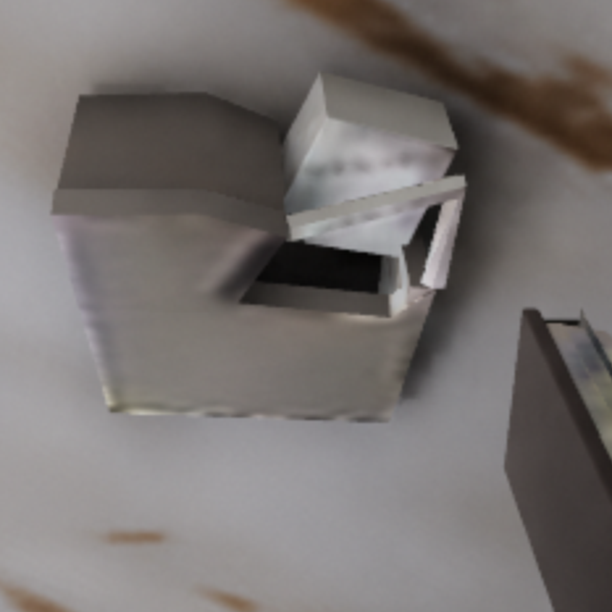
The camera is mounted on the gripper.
Of the spot at pixel (258, 208) and the spot at pixel (600, 206), which has the smaller depth?
A. the spot at pixel (600, 206)
B. the spot at pixel (258, 208)
B
What's the distance from my viewpoint to the small grey bracket @ (187, 324)?
A. 0.407 m
B. 0.633 m
C. 0.262 m
D. 0.169 m
D
What's the camera depth reading for the spot at pixel (466, 114)?
A. 0.175 m
B. 0.800 m
C. 0.374 m
A
Which of these is closer to the viewer: the spot at pixel (600, 250) or the spot at pixel (566, 526)?
A. the spot at pixel (600, 250)
B. the spot at pixel (566, 526)
B
What distance separates the spot at pixel (266, 390) from the camera?
A. 0.341 m
B. 0.617 m
C. 0.189 m
D. 0.105 m
C
